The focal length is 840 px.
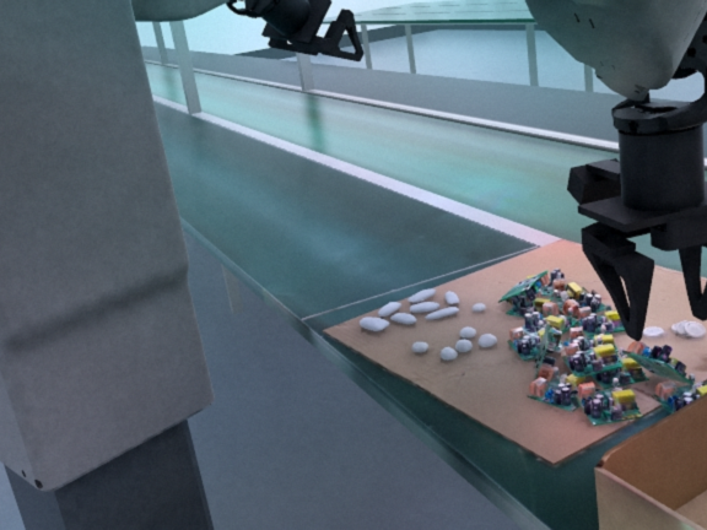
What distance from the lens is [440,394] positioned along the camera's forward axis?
30.91 inches

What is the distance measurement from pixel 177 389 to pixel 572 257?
1.912ft

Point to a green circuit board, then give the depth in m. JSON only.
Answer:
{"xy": [620, 400], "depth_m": 0.704}

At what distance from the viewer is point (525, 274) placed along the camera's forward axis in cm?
103.4

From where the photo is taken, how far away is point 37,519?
70.9 cm

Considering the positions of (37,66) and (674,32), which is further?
(37,66)

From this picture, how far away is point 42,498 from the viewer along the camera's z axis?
67.8 cm

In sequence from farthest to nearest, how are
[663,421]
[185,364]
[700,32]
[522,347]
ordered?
[522,347]
[185,364]
[663,421]
[700,32]

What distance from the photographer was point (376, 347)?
90.2cm

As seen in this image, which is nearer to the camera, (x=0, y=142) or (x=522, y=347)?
(x=0, y=142)

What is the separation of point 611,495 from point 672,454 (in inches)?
3.21

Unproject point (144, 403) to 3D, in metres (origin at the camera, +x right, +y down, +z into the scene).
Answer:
(-0.162, 0.107, 0.657)

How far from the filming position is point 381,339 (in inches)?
36.24

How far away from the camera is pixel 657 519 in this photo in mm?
488

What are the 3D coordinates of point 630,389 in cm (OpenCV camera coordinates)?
(23.6, 10.6, 71.2)

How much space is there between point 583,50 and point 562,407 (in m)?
0.337

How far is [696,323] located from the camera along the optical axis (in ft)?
2.688
